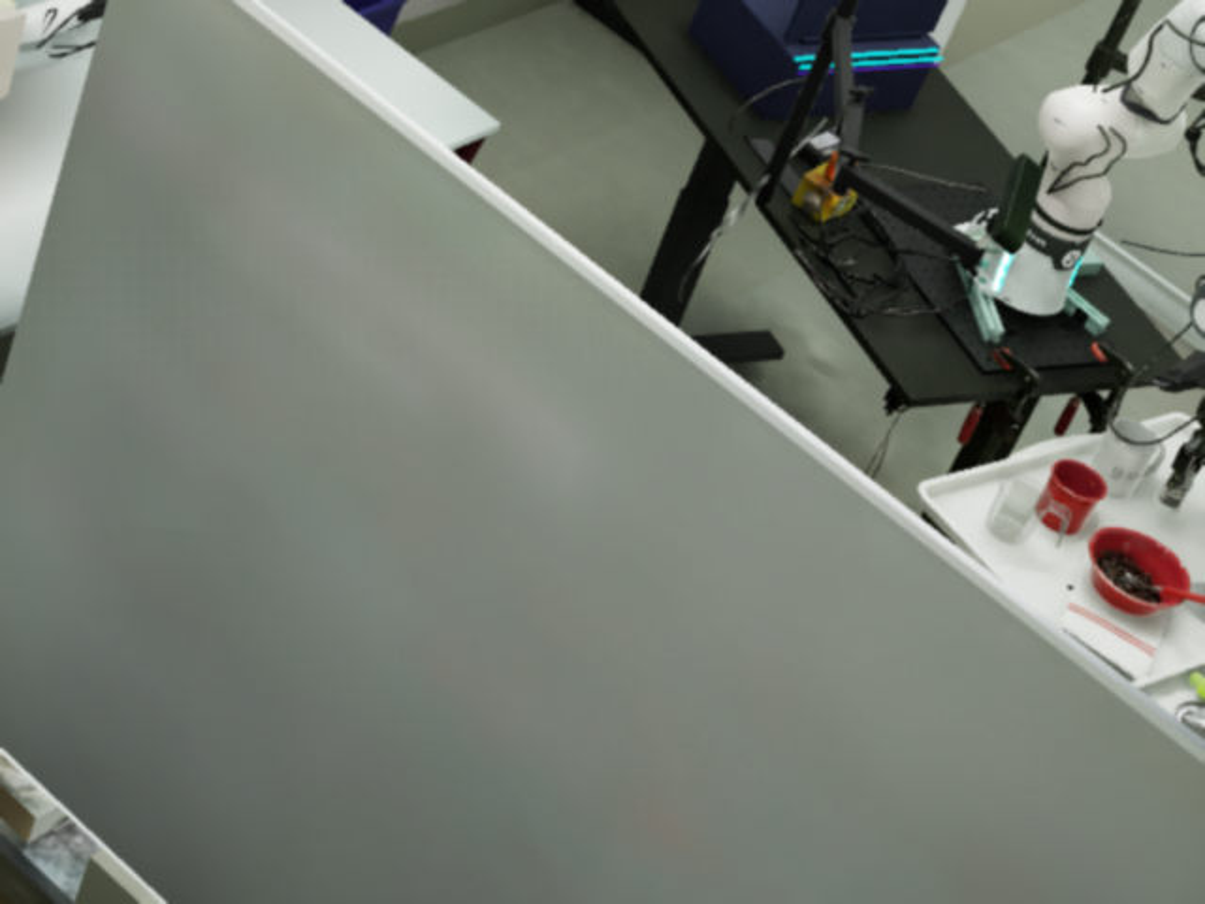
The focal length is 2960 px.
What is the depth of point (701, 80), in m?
4.969
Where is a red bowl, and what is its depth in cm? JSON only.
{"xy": [1153, 560], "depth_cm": 440.4}
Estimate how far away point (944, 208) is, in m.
4.906
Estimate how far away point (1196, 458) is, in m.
4.426
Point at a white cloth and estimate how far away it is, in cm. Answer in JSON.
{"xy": [1100, 628], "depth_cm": 427.1}
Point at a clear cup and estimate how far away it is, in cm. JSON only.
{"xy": [1021, 518], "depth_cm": 432.5}
